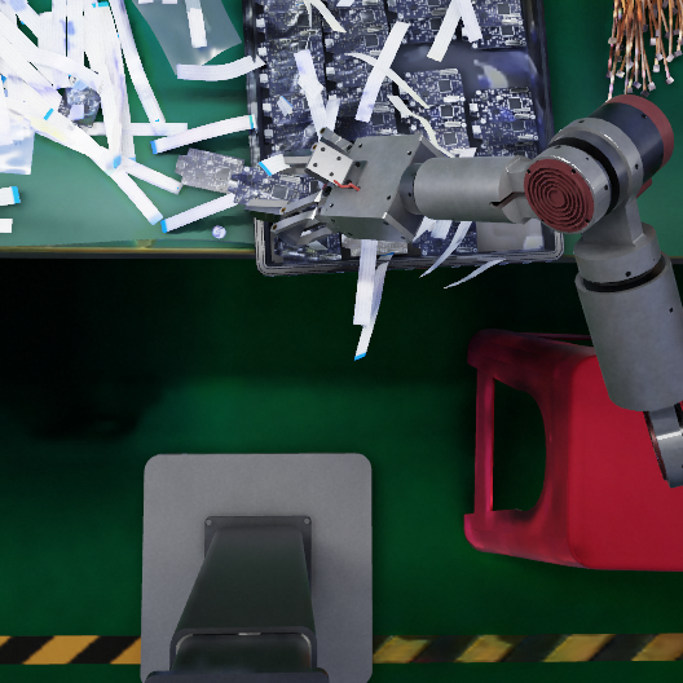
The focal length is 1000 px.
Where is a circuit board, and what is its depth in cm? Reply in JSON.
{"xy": [208, 168], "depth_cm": 108.7}
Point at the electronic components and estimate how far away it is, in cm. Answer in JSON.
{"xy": [285, 14], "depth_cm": 110.5}
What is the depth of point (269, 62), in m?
1.097
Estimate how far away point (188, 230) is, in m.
1.088
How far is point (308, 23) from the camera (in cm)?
110.4
